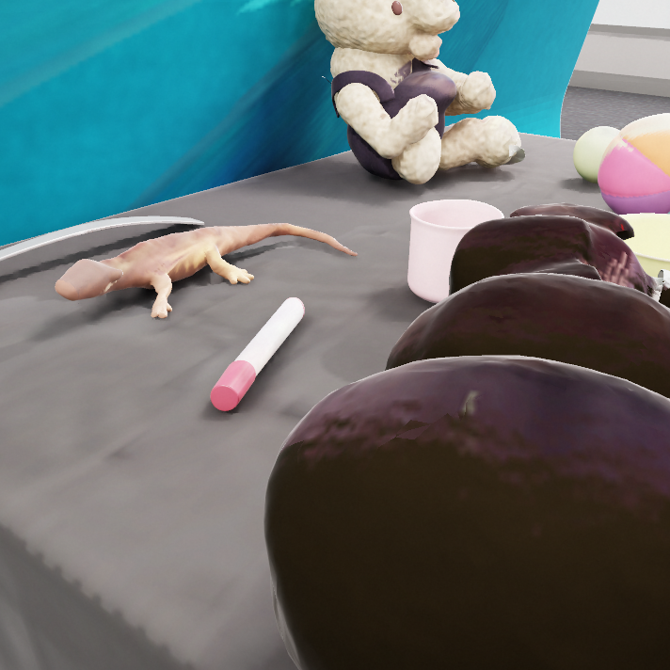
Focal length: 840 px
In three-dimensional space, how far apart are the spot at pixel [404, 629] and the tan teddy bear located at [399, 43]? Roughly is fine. 0.78 m
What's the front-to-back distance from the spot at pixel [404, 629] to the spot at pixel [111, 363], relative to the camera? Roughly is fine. 0.32 m
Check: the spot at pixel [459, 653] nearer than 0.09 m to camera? No
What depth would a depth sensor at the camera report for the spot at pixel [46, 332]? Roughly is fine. 0.58 m
